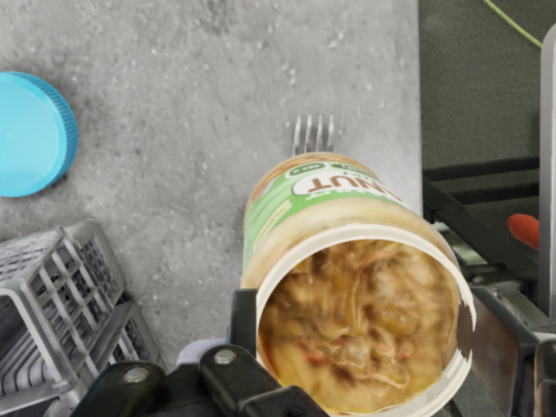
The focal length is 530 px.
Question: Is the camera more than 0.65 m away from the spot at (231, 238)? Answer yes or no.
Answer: no

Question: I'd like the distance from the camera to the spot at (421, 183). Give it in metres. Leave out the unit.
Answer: 0.337

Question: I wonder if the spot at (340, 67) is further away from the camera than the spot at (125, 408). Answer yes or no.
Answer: yes

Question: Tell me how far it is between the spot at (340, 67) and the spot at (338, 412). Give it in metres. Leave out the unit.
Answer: 0.211

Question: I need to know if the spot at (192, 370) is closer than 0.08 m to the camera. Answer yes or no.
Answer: no

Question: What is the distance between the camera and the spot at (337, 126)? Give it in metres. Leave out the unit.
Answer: 0.326

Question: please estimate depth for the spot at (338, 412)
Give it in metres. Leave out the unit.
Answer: 0.168

